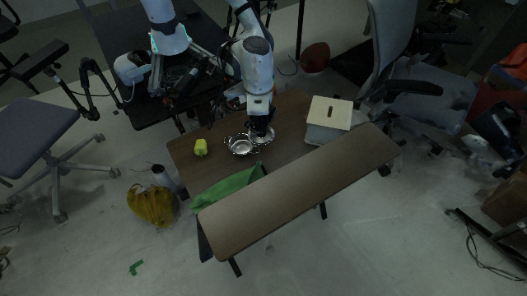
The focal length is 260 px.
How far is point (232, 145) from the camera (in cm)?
98.4
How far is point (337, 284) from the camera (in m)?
1.314
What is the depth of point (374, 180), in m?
1.657
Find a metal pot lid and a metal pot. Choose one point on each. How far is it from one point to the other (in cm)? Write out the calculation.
Metal pot lid: at (258, 141), depth ≈ 92.6 cm
Metal pot: at (241, 140), depth ≈ 99.8 cm
Difference in the image plane ≈ 6.8 cm
Depth difference = 99.8 - 92.6 = 7.2 cm
Total distance = sqrt(difference in the image plane^2 + depth difference^2) = sqrt(6.8^2 + 7.2^2) = 9.9 cm
